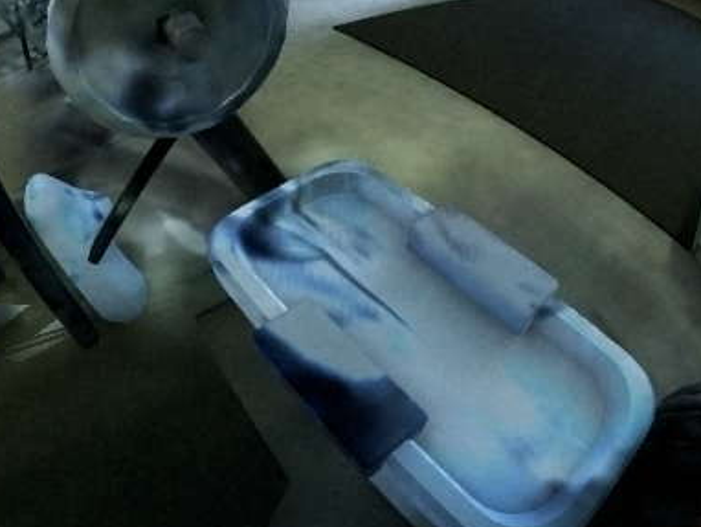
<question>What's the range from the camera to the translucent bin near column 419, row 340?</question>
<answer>9.7 inches.</answer>
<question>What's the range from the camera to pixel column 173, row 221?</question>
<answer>25.4 inches.</answer>
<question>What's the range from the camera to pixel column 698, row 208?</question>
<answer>25.7 inches.</answer>
